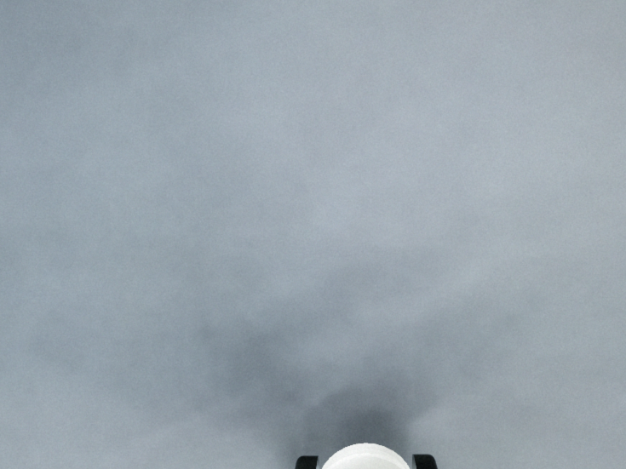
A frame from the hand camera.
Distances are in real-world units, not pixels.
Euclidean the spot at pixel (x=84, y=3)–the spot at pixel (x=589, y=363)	198 millimeters
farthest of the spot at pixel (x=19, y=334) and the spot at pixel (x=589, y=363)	the spot at pixel (x=19, y=334)
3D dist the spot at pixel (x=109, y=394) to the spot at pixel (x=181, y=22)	122 millimeters
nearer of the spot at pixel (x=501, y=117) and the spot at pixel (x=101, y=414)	the spot at pixel (x=501, y=117)
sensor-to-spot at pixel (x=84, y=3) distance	136 millimeters
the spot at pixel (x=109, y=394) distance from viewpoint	145 millimeters
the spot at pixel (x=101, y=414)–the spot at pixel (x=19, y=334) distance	38 millimeters
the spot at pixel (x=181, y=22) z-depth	133 millimeters
